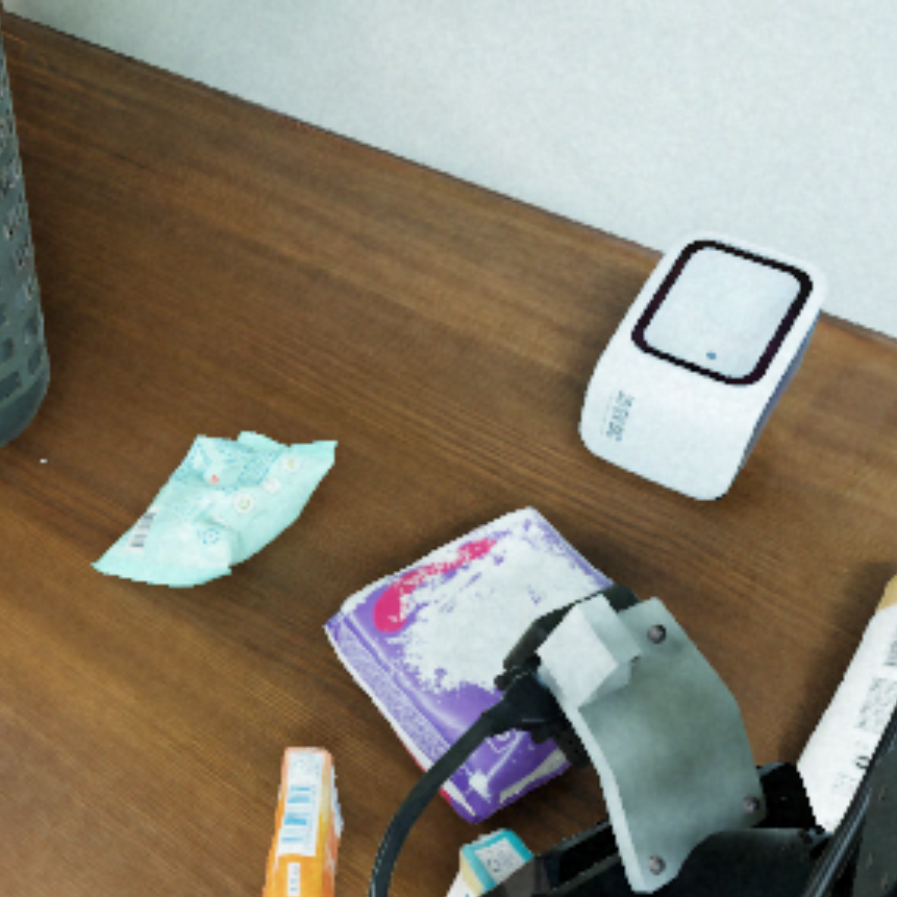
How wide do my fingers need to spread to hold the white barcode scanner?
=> 9.2 cm
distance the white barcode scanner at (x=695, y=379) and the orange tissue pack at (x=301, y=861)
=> 33.3 cm
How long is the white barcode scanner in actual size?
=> 13.6 cm
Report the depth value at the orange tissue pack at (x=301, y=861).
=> 44.3 cm
